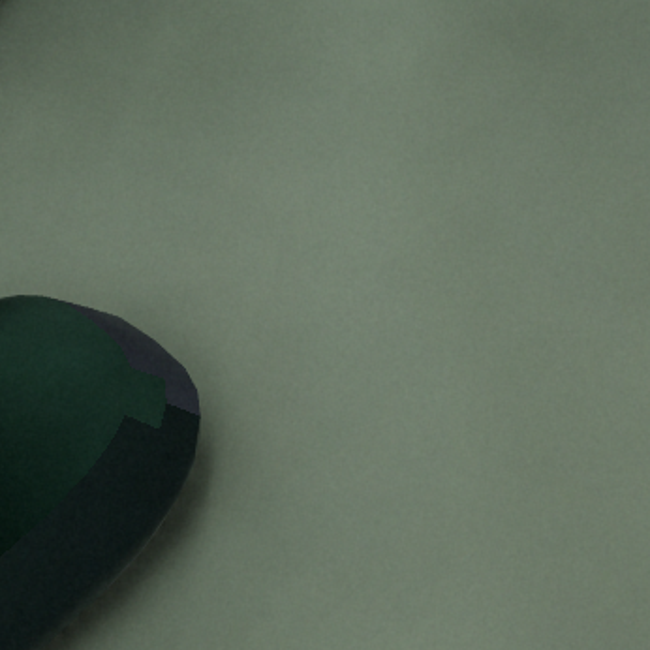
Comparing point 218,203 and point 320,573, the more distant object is point 218,203.
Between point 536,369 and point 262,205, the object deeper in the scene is point 262,205.
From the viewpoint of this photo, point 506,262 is 8in away.
